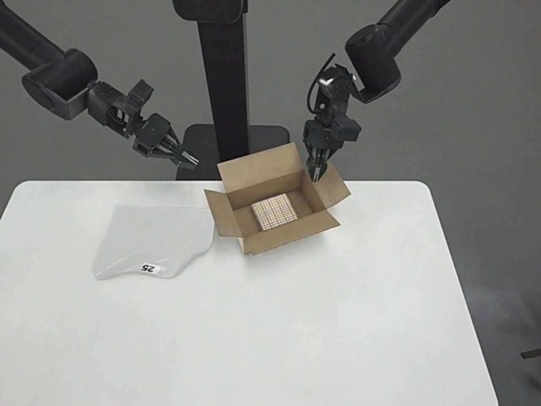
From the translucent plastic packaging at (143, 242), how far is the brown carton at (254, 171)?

34.0 cm

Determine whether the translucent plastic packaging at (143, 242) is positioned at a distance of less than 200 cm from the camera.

yes

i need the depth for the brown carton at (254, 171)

83.8 cm

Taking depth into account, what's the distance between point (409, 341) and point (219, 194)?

55.5 cm

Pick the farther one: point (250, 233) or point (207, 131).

point (207, 131)

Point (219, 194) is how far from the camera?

79.5 cm

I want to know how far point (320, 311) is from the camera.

77.5 cm

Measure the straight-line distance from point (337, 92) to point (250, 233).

41.6 cm

